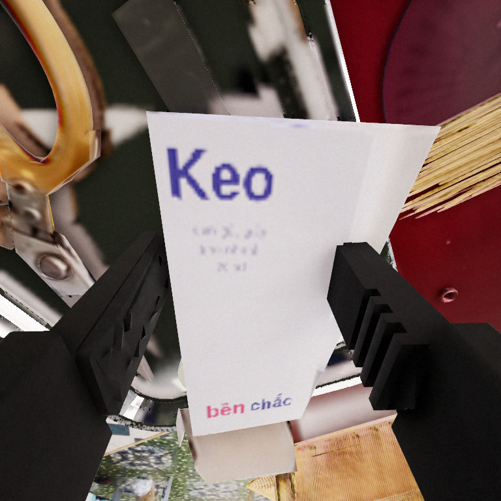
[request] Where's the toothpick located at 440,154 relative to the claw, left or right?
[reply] right
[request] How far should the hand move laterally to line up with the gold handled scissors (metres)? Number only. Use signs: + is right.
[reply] -0.060
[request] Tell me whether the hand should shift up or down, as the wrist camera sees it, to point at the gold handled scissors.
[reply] up
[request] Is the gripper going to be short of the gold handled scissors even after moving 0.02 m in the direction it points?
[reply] Yes
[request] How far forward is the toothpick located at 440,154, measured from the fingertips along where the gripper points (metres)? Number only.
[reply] 0.051
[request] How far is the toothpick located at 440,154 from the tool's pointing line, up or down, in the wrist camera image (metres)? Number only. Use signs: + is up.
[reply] 0.018
